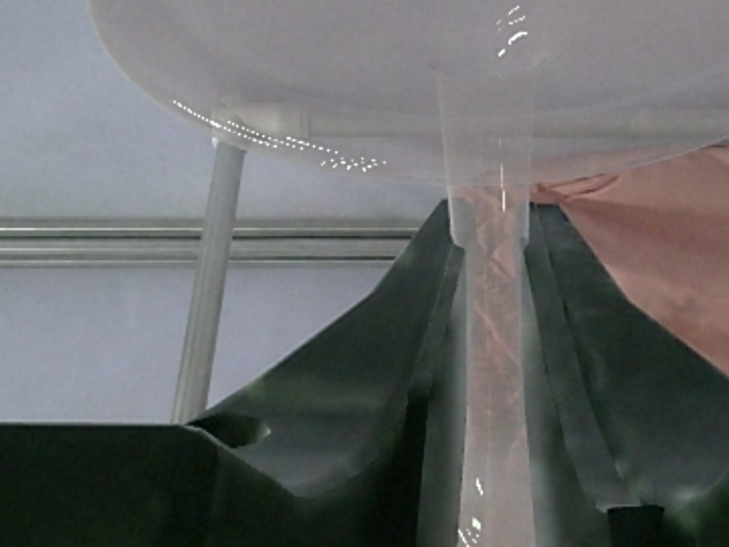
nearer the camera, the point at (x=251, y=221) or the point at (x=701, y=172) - The point at (x=701, y=172).
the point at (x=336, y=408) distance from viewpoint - 0.082 m.
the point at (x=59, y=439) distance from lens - 0.036 m.
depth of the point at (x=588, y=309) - 0.104 m.
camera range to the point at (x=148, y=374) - 0.916 m.
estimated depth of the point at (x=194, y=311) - 0.701 m.
